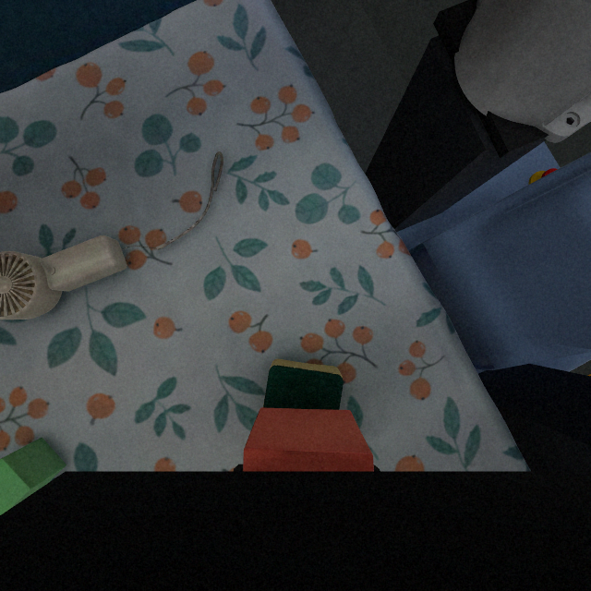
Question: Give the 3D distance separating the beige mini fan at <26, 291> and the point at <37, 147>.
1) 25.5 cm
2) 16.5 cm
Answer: 2

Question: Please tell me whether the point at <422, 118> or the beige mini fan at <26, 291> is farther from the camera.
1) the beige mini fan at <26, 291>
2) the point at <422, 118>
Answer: 2

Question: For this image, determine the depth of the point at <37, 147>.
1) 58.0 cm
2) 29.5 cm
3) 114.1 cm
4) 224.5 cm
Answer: 2

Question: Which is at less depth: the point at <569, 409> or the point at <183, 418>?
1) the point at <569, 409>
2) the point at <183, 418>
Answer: 2

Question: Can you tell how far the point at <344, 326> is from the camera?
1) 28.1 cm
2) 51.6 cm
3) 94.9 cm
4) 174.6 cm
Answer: 1

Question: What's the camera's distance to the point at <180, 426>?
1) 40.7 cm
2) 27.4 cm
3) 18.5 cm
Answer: 2

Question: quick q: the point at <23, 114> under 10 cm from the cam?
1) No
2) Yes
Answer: 1

